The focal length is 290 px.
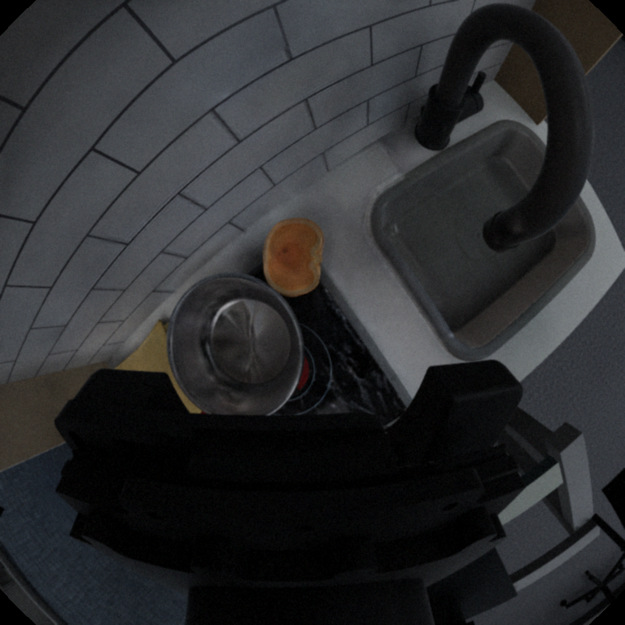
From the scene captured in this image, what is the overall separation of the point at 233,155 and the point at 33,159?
11.8 centimetres

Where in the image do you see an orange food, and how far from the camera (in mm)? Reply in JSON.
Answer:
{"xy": [299, 263], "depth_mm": 222}

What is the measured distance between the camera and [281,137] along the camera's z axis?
167 mm

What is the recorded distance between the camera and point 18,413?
151 mm

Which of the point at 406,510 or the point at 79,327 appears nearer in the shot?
the point at 406,510

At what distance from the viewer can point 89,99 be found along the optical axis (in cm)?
6.3

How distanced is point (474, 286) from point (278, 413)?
0.251 meters

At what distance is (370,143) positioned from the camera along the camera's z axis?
0.243 meters

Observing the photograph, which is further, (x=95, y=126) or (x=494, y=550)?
(x=494, y=550)

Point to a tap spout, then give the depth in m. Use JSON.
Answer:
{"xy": [505, 230], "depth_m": 0.133}

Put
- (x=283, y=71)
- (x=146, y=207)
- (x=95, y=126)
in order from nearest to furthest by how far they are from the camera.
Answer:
(x=95, y=126) < (x=283, y=71) < (x=146, y=207)

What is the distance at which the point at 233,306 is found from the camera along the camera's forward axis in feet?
0.863

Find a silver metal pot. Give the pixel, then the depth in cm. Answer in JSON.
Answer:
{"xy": [227, 360], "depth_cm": 26.6}

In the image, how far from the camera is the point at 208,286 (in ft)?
0.748

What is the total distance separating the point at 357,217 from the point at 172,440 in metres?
0.244

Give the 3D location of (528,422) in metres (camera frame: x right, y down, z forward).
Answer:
(0.363, 0.185, 0.362)

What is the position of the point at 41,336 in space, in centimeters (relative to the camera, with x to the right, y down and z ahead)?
(-21.8, 1.9, 15.8)

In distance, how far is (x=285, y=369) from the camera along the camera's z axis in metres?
0.257

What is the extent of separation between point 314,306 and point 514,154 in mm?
306

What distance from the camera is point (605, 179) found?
0.685 metres
